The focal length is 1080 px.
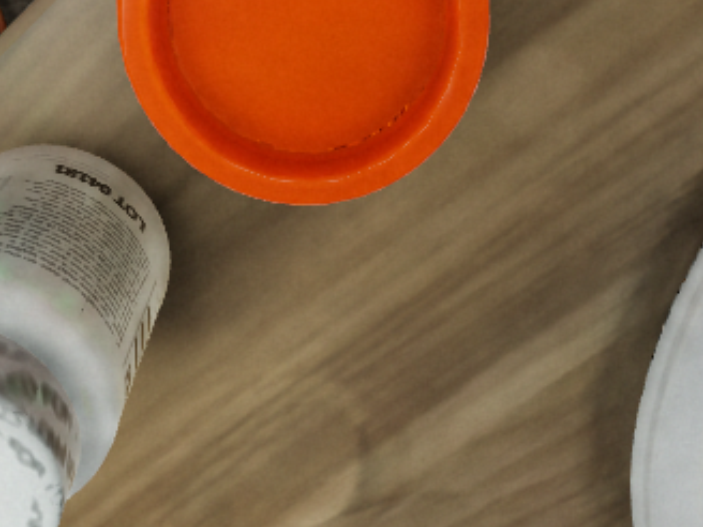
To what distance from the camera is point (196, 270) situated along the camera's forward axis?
0.749 feet

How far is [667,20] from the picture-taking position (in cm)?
20.5

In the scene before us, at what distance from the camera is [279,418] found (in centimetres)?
24.4

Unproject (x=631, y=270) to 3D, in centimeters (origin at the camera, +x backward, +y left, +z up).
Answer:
(-22.7, -5.9, -0.2)

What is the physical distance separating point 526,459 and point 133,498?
9.4 cm

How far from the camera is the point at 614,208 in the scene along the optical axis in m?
0.221

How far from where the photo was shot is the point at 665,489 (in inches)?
8.74

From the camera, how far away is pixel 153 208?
217 mm

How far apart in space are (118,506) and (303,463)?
0.047 meters

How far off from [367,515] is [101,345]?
10.8cm

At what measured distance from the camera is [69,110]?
0.214m

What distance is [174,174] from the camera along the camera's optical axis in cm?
21.9

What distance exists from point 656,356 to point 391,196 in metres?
0.061

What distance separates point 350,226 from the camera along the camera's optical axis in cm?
22.3

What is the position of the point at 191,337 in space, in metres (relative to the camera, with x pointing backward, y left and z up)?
(-0.235, 0.035, -0.016)

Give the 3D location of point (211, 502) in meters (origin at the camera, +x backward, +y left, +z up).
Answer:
(-0.254, 0.034, -0.057)

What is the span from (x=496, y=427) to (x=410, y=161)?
10.4 cm

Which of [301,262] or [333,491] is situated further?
[333,491]

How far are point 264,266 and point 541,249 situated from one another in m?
0.058

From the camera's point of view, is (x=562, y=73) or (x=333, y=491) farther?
(x=333, y=491)
